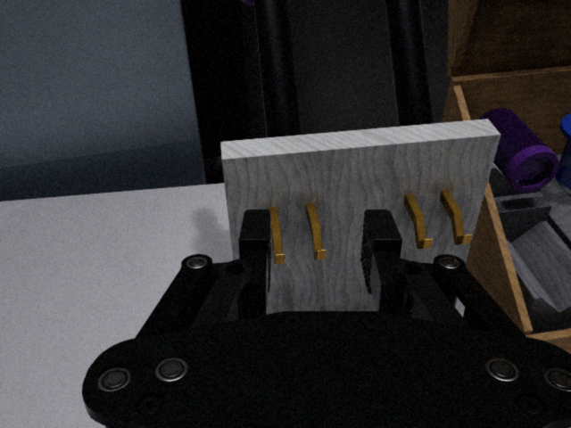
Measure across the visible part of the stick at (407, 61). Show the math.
True size ≈ 1.7 cm
Endpoints: (390, 63), (426, 60)
Size in the image = √((426 − 390)² + (63 − 60)²) = 36 px
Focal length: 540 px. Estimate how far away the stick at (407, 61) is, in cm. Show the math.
Distance from the camera = focal length × true size ÷ size in the image = 540 × 1.7 ÷ 36 = 25.5 cm
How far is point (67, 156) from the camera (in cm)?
56.2
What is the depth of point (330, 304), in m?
0.304
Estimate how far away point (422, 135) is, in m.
0.243
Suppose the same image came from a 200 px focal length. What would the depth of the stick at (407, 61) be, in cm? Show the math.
Distance from the camera = focal length × true size ÷ size in the image = 200 × 1.7 ÷ 36 = 9.4 cm
